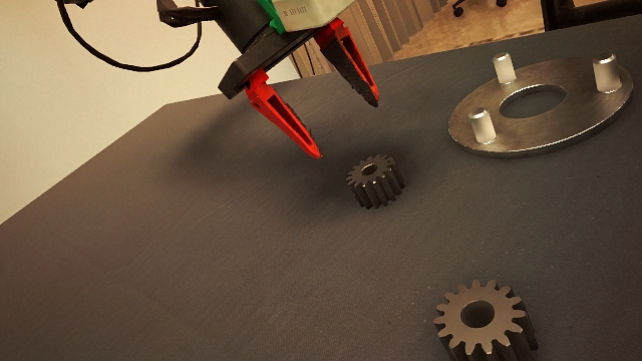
From this vantage point, how far off is the silver gear at (378,178)?
about 13.5 inches
Depth comparison between the spot at pixel (131,289) and the silver carrier at (477,114): which is farther?
the spot at pixel (131,289)
From where the camera is, is the spot at pixel (56,284) the more distant one compared to the spot at pixel (529,263)?
yes
what's the real distance the silver carrier at (477,114) to the silver gear at (378,178)
about 3.5 inches
which is deeper the spot at pixel (464,49) or the spot at pixel (640,17)
the spot at pixel (464,49)
